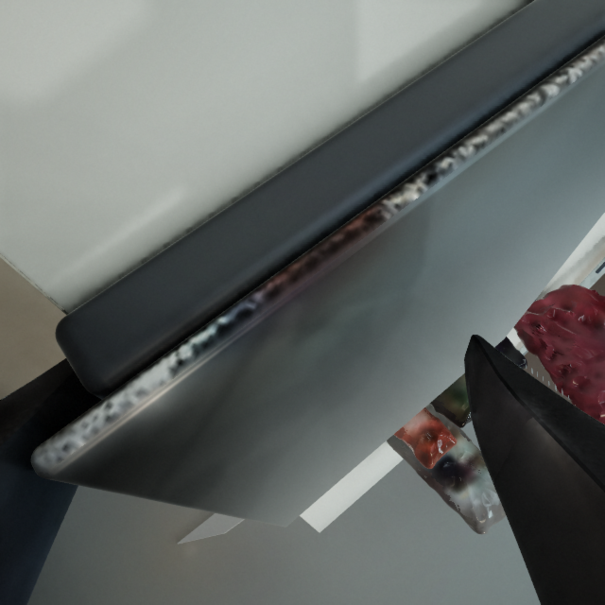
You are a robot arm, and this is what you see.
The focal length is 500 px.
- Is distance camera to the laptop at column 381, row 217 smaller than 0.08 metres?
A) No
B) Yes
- A
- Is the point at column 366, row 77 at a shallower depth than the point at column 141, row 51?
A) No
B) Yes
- A
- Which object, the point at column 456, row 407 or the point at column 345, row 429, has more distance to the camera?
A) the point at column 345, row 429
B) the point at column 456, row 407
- B
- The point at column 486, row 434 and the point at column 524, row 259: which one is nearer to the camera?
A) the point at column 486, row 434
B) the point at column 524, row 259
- A
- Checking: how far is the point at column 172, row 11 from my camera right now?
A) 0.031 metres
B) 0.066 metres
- B
